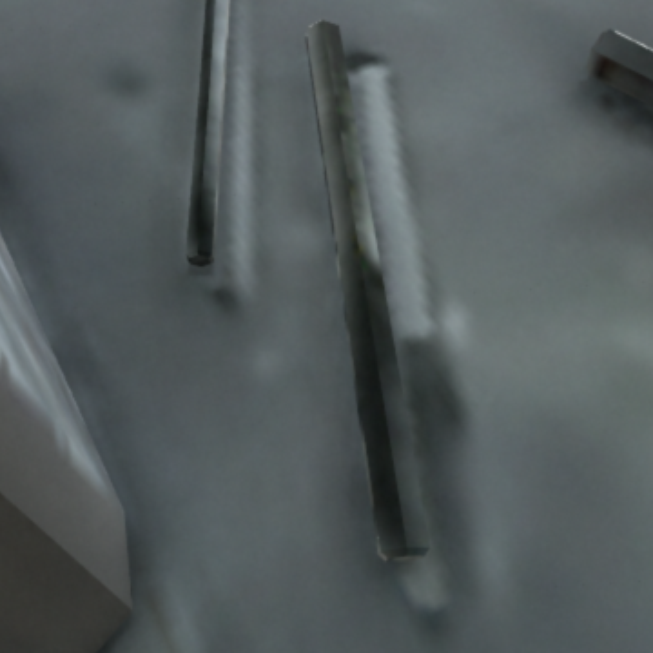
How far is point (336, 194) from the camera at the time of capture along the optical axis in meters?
0.10

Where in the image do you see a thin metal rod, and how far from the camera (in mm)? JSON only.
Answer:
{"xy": [196, 220], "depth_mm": 99}

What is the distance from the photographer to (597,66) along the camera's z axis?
0.358 ft

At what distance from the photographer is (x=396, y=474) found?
8.0 centimetres

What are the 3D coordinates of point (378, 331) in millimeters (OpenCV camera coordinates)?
(6, 0, 89)

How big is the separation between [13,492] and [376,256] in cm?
5.4

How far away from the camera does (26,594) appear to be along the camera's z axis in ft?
0.19

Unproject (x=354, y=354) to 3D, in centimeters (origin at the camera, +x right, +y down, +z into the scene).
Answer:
(0.3, 0.3, 8.8)

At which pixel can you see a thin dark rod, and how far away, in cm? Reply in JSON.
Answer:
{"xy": [338, 131], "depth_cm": 10.2}

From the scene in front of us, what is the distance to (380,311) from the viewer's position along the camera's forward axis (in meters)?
0.09

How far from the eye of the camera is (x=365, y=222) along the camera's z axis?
96 millimetres

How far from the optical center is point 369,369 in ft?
0.28

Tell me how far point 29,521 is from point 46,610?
14mm

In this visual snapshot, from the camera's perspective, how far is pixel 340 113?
10.4 centimetres
